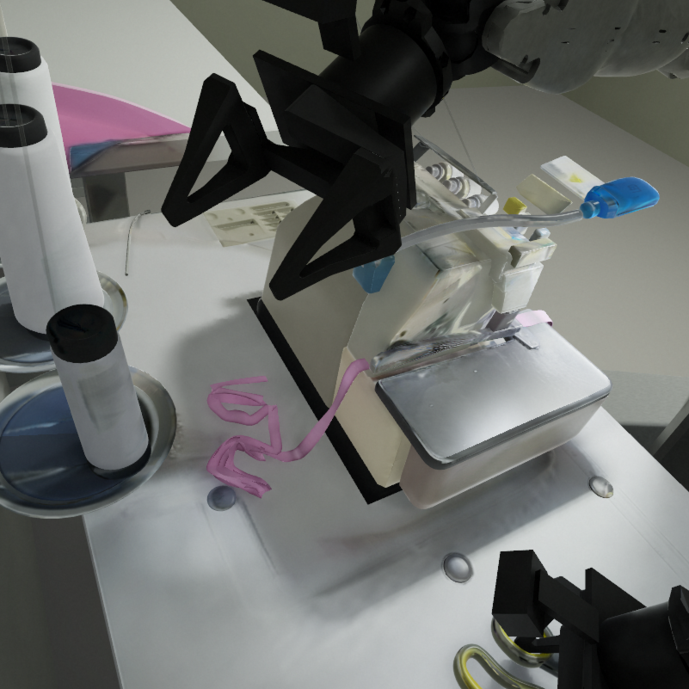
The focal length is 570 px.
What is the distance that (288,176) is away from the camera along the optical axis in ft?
1.140

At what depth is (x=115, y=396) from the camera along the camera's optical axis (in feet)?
1.162

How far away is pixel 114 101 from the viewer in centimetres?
96.7

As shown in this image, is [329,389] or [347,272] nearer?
[347,272]

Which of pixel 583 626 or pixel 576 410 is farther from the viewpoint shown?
pixel 576 410

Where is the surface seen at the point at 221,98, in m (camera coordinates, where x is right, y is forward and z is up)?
(-0.064, 0.296, 0.129)

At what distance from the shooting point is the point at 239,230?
32.68 inches

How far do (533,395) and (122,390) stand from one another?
0.347 metres

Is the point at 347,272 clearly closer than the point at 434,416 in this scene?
No

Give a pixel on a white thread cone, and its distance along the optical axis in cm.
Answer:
(110, 448), 38.2 cm

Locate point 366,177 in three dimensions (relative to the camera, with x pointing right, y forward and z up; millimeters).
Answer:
(11, 261, 77)

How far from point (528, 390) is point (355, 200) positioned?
0.322 m

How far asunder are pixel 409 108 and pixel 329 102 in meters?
0.051

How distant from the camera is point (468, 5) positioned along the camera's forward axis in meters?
0.315

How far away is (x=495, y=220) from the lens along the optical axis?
0.405 m

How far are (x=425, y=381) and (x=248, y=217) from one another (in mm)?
471

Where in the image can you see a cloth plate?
(498, 424)

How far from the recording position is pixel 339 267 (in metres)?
0.298

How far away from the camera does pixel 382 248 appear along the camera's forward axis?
1.001 ft
